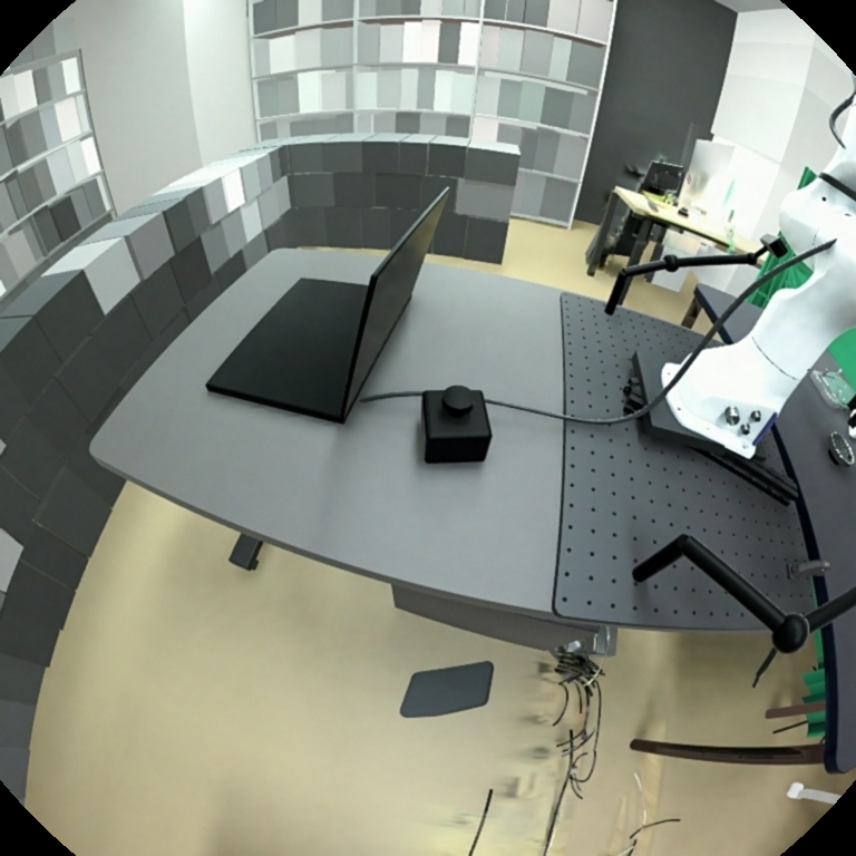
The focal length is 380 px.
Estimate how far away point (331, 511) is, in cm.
43.6
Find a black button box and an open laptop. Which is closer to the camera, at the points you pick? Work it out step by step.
Black button box: at (455, 418), depth ≈ 45.8 cm
Open laptop: at (332, 344), depth ≈ 59.8 cm
Depths: 45.8 < 59.8
Answer: black button box
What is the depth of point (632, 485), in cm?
46.1
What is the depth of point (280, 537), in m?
0.409
